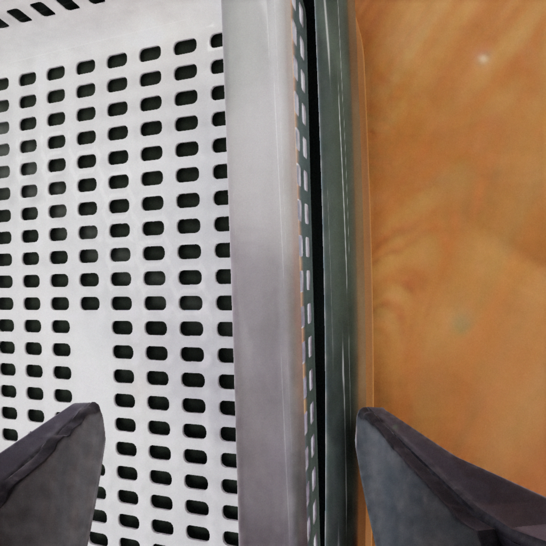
Estimate the camera's range to the surface at (x=156, y=61).
Approximately 24.6cm.

quick q: the surface at (x=239, y=58) farther from cam than the surface at (x=106, y=33)?
nope

What is the direct line distance between the surface at (x=106, y=33) and the surface at (x=239, y=58)?
Best guess: 16.0cm.

Need depth of the surface at (x=304, y=98) from the camera.
20.6cm, roughly.

